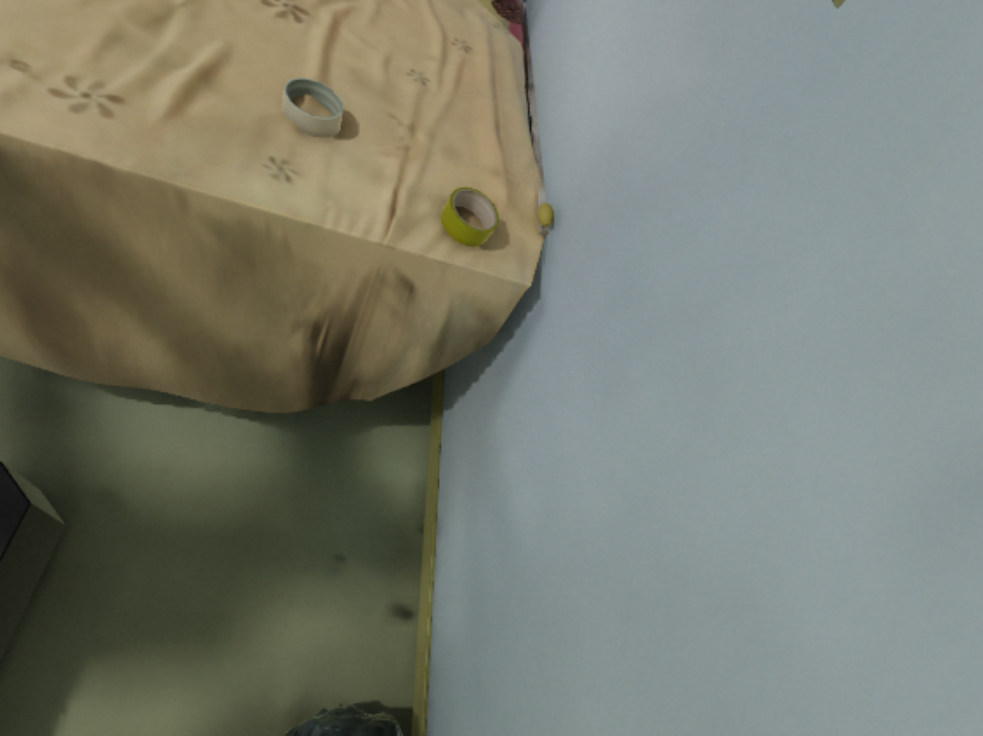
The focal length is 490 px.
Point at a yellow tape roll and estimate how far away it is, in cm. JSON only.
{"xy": [485, 214], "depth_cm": 87.2}
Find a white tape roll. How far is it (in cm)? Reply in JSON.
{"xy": [329, 129], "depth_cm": 77.7}
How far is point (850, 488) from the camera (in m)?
0.373
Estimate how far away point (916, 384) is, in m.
0.346
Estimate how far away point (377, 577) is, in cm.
124.0
